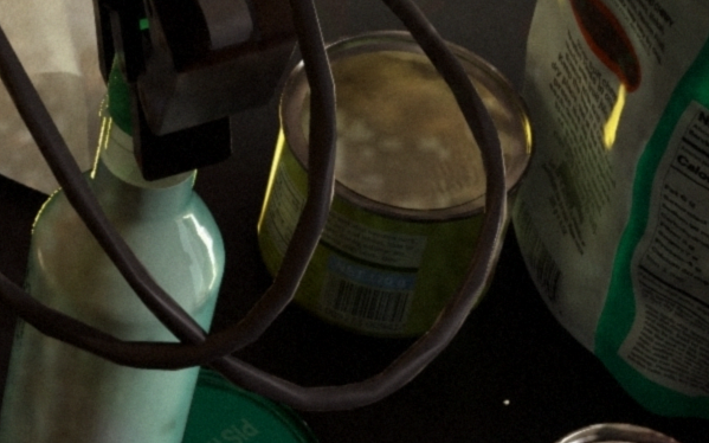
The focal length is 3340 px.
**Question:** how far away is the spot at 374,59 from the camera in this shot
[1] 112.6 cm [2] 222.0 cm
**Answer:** [1] 112.6 cm

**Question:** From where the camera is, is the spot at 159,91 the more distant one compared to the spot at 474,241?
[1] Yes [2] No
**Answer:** [2] No

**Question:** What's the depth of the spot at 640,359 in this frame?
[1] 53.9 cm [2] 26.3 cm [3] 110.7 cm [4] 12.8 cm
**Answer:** [3] 110.7 cm

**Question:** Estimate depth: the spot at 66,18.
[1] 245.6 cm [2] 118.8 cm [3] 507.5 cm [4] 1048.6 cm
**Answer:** [2] 118.8 cm

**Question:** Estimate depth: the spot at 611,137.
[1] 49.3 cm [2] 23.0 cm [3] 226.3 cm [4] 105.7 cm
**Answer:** [4] 105.7 cm

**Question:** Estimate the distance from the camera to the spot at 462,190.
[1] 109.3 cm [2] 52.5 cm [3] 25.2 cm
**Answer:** [1] 109.3 cm

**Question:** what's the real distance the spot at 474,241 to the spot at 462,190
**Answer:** 1.8 cm

